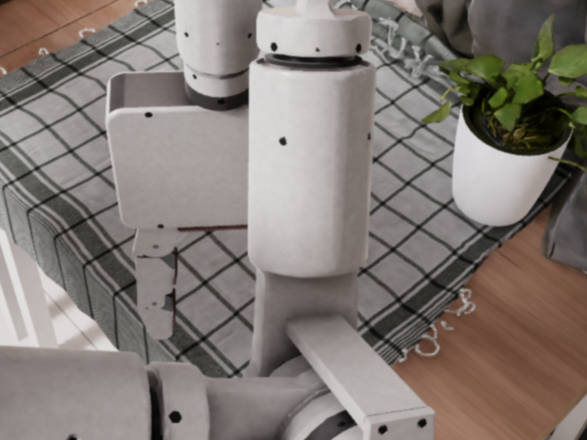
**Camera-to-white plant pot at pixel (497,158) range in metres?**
1.141 m.

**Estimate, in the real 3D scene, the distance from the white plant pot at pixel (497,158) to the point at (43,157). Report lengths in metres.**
0.622 m.

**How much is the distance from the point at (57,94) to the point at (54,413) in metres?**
1.005 m.

